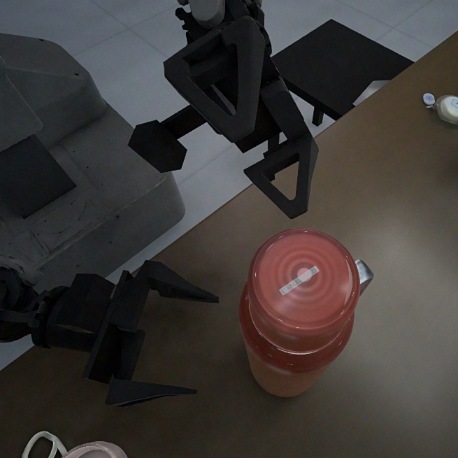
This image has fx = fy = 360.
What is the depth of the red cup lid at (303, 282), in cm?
20.7
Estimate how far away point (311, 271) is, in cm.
19.1
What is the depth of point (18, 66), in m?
0.74
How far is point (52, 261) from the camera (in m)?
0.71
